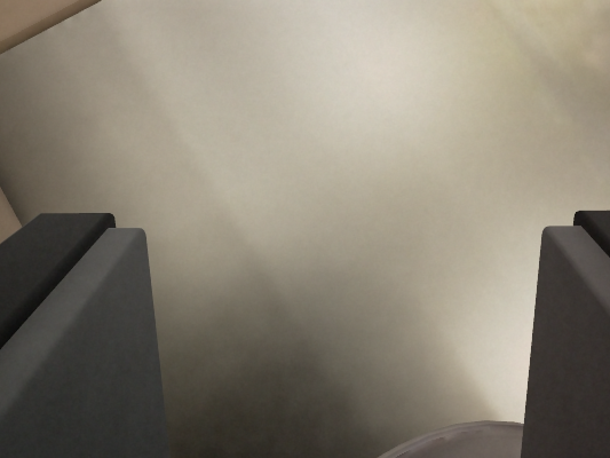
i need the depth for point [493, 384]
~27.0 centimetres.

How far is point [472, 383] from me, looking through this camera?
~27.1 centimetres.

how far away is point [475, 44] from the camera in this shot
~29.0 centimetres.

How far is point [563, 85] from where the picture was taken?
~28.3 centimetres.

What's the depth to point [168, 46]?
~30.5 centimetres.

